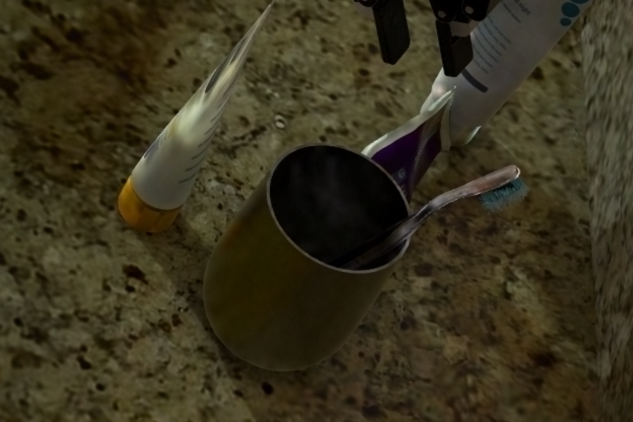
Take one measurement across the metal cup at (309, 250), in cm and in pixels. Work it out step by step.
True size ≈ 12.2 cm
Edges: (238, 356), (372, 160)
Size in the image = √((372 - 238)² + (356 - 160)²) = 237 px
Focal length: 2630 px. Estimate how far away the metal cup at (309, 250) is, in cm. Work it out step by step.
Distance from the camera = focal length × true size / size in the image = 2630 × 12.2 / 237 = 135.4 cm
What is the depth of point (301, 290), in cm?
130.6
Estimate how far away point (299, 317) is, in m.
1.32
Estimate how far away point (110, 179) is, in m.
1.41
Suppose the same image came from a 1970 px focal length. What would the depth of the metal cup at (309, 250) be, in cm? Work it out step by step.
Distance from the camera = focal length × true size / size in the image = 1970 × 12.2 / 237 = 101.4 cm
